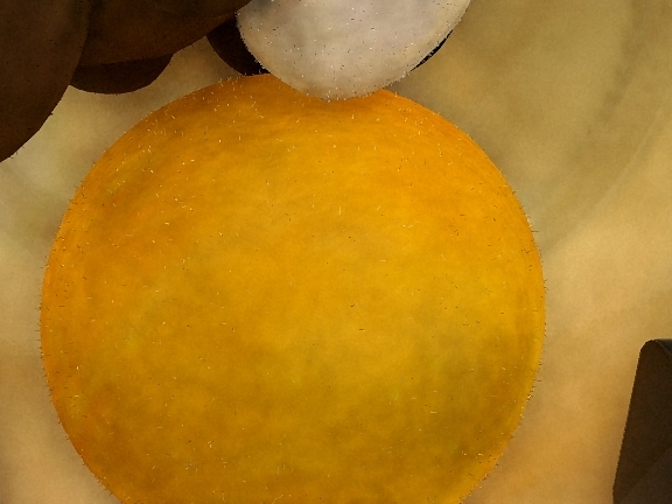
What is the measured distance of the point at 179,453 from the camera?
6.8 centimetres

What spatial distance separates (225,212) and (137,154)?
16mm

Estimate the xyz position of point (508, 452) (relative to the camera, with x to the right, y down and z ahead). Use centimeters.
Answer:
(2.7, 3.1, 10.7)

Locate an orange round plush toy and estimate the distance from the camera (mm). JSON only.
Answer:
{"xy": [201, 358], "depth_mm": 65}

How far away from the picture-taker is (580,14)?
10.1cm

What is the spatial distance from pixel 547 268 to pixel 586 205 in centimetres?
1.3

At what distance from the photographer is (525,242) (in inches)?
3.11

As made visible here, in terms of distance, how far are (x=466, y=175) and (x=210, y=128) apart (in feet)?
0.092

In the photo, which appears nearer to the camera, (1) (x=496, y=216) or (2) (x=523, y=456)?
(1) (x=496, y=216)

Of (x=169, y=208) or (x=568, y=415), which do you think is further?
(x=568, y=415)

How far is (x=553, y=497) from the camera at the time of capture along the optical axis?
0.099 metres

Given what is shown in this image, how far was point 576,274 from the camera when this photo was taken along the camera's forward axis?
0.116 metres

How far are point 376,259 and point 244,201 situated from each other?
0.014m

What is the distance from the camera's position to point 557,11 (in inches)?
3.95

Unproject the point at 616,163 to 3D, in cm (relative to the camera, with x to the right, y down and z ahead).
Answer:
(4.6, -1.4, 11.3)

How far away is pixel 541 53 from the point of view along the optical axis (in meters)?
0.105

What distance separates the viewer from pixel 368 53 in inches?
2.48
